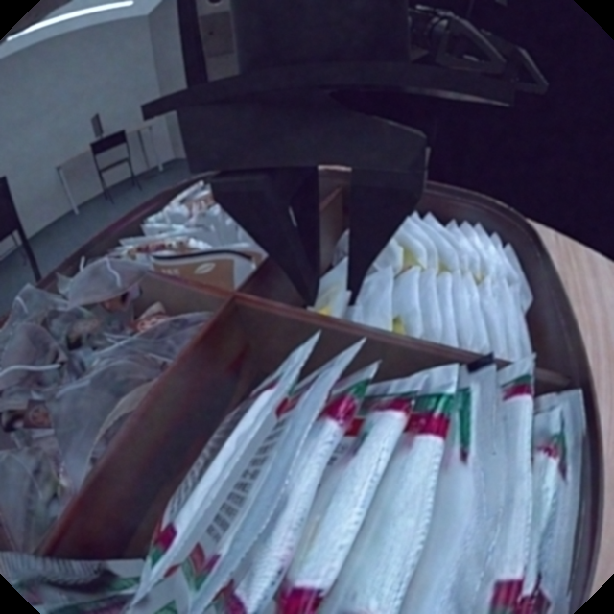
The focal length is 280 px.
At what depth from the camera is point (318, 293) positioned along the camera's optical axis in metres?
0.141

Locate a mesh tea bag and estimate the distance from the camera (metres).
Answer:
(101,280), 0.100 metres

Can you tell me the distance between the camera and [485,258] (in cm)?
13.1

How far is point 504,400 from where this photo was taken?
0.187 feet

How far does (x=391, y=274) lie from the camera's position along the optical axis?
13.4 cm

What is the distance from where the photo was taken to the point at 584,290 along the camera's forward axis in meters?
0.164

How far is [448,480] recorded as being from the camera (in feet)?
0.171

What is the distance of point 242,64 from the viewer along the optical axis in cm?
5.8

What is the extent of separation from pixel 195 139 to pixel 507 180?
141.9 cm

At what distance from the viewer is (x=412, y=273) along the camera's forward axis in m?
0.127

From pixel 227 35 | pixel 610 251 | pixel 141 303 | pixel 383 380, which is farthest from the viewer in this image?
pixel 610 251

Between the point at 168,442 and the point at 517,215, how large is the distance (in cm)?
20.5

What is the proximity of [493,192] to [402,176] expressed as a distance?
1.378m

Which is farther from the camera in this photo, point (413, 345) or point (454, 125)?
point (454, 125)

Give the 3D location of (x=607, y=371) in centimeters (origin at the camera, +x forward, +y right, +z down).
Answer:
(10.7, 20.4, 4.4)

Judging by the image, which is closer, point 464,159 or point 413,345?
point 413,345

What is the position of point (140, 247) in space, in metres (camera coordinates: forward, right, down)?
(0.141, -0.097, -0.034)

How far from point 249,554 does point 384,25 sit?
124mm
